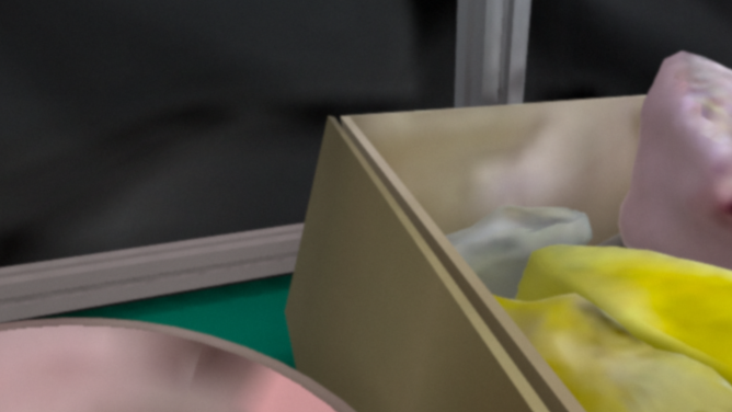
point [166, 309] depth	36.9 cm.
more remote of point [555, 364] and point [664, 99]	Point [664, 99].
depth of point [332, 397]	12.6 cm.
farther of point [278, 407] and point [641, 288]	Point [641, 288].
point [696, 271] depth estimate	18.2 cm.
